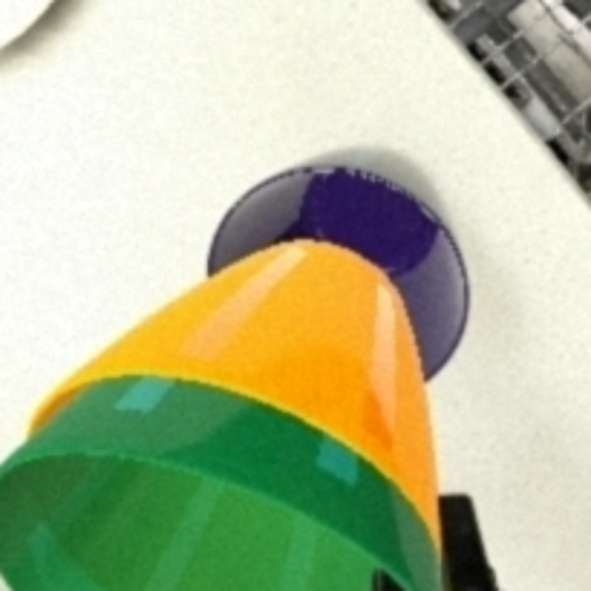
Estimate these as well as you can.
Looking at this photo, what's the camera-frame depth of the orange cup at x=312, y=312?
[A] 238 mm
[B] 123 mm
[B] 123 mm
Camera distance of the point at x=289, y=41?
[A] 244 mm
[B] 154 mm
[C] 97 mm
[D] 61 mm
[A] 244 mm
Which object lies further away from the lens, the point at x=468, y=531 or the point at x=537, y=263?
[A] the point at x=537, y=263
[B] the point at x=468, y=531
[A] the point at x=537, y=263
